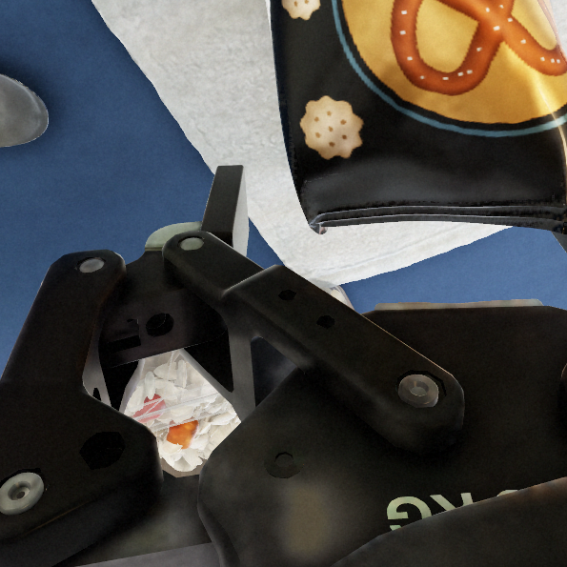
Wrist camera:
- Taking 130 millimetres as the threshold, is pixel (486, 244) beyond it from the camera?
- yes
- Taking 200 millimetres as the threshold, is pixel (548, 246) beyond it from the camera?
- yes
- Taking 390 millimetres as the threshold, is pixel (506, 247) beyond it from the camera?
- no
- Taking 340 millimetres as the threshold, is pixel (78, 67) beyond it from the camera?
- no
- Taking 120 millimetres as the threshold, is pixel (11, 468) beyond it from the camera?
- no
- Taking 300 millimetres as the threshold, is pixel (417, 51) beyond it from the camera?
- no
